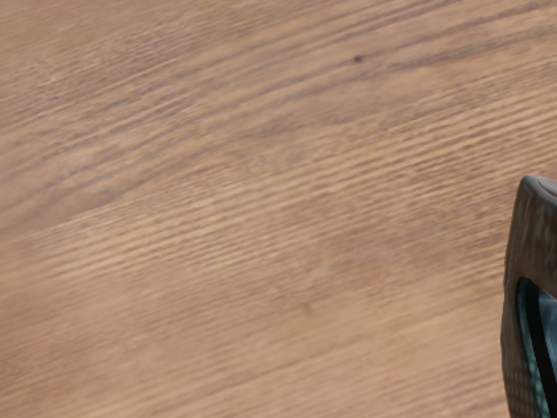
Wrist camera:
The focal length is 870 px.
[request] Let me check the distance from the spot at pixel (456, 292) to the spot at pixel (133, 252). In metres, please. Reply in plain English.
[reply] I'd say 0.086 m.
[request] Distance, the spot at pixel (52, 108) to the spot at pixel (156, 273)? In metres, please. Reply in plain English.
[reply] roughly 0.065 m
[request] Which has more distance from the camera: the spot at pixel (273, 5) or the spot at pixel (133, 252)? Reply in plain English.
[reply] I'd go with the spot at pixel (273, 5).
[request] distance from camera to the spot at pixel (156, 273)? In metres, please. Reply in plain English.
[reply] Approximately 0.234 m.
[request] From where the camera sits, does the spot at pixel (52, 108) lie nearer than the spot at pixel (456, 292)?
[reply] No
